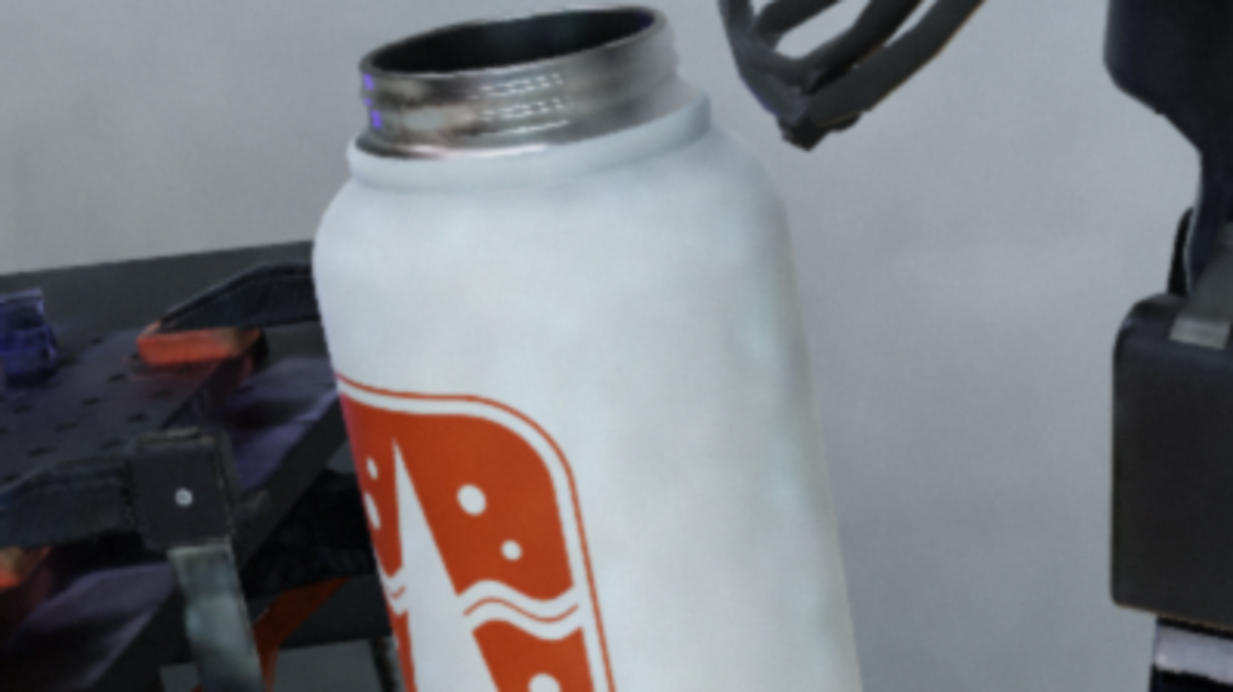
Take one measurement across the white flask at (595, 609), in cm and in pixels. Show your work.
True size ≈ 8.8 cm
Edges: (395, 650), (840, 561)
Apparent size = √((840 - 395)² + (650 - 561)²) = 454 px
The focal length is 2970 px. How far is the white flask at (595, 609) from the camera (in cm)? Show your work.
Depth = focal length · true size / apparent size = 2970 · 8.8 / 454 = 57.6 cm
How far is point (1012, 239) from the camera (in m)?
2.213
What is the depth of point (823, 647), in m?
0.580
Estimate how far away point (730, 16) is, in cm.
40.3
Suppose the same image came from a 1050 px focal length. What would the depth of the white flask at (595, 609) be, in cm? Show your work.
Depth = focal length · true size / apparent size = 1050 · 8.8 / 454 = 20.4 cm
